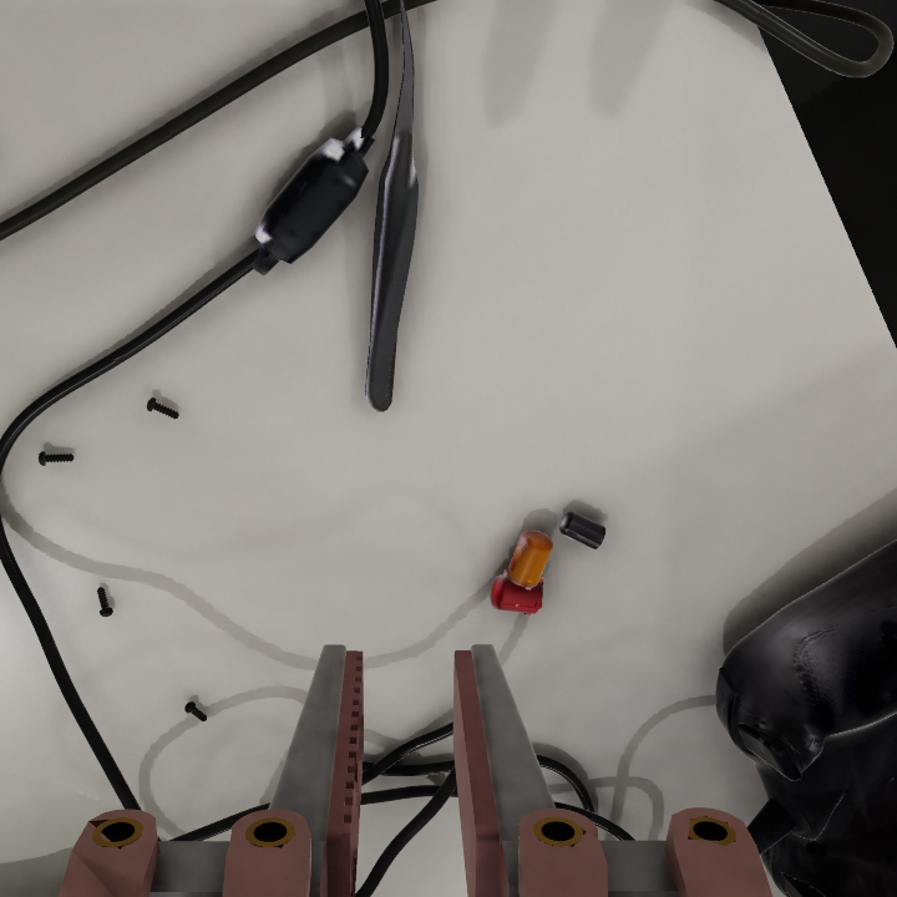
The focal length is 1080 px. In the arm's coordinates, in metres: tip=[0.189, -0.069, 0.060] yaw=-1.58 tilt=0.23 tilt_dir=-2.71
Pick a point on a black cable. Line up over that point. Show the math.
Black cable: at (336, 158)
Spot straight below the gripper: (359, 417)
Gap right in the image ≈ -0.005 m
Gap up in the image ≈ 0.074 m
Image right, in the arm's axes = (cos(yaw), sin(yaw)) = (cos(-1.58), sin(-1.58)) = (-0.009, -1.000)
Image up, in the arm's axes = (-sin(yaw), cos(yaw)) = (1.000, -0.009)
Move = gap right × image right + gap up × image up = -0.005 × (-0.009, -1.000) + 0.074 × (1.000, -0.009) = (0.074, 0.004) m
New position = tip + move = (0.189, -0.069) + (0.074, 0.004) = (0.263, -0.065) m
Length of the move = √(0.074² + 0.004²) = 0.074 m
Lined up before moving (within 0.02 m)? 0.074 ≥ 0.02, so no
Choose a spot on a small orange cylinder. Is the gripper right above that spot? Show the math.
Small orange cylinder: at (522, 564)
Spot straight below the gripper: (359, 417)
Gap right in the image ≈ 0.046 m
Gap up in the image ≈ -0.047 m
Image right, in the arm's axes = (cos(yaw), sin(yaw)) = (cos(-1.58), sin(-1.58)) = (-0.009, -1.000)
Image up, in the arm's axes = (-sin(yaw), cos(yaw)) = (1.000, -0.009)
Move = gap right × image right + gap up × image up = 0.046 × (-0.009, -1.000) + (-0.047) × (1.000, -0.009) = (-0.047, -0.046) m
New position = tip + move = (0.189, -0.069) + (-0.047, -0.046) = (0.142, -0.115) m
Length of the move = √((-0.047)² + (-0.046)²) = 0.066 m
Lined up (within 0.02 m)? 0.066 ≥ 0.02, so no
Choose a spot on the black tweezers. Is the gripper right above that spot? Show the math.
Black tweezers: at (396, 206)
Spot straight below the gripper: (359, 417)
Gap right in the image ≈ 0.009 m
Gap up in the image ≈ 0.061 m
Image right, in the arm's axes = (cos(yaw), sin(yaw)) = (cos(-1.58), sin(-1.58)) = (-0.009, -1.000)
Image up, in the arm's axes = (-sin(yaw), cos(yaw)) = (1.000, -0.009)
Move = gap right × image right + gap up × image up = 0.009 × (-0.009, -1.000) + 0.061 × (1.000, -0.009) = (0.061, -0.010) m
New position = tip + move = (0.189, -0.069) + (0.061, -0.010) = (0.250, -0.079) m
Length of the move = √(0.061² + (-0.010)²) = 0.062 m
Lined up (within 0.02 m)? 0.062 ≥ 0.02, so no
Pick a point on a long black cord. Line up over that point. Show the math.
Long black cord: at (261, 76)
Spot straight below the gripper: (359, 417)
Gap right in the image ≈ -0.023 m
Gap up in the image ≈ 0.093 m
Image right, in the arm's axes = (cos(yaw), sin(yaw)) = (cos(-1.58), sin(-1.58)) = (-0.009, -1.000)
Image up, in the arm's axes = (-sin(yaw), cos(yaw)) = (1.000, -0.009)
Move = gap right × image right + gap up × image up = -0.023 × (-0.009, -1.000) + 0.093 × (1.000, -0.009) = (0.093, 0.022) m
New position = tip + move = (0.189, -0.069) + (0.093, 0.022) = (0.282, -0.047) m
Length of the move = √(0.093² + 0.022²) = 0.096 m
Lined up before moving (within 0.02 m)? 0.096 ≥ 0.02, so no
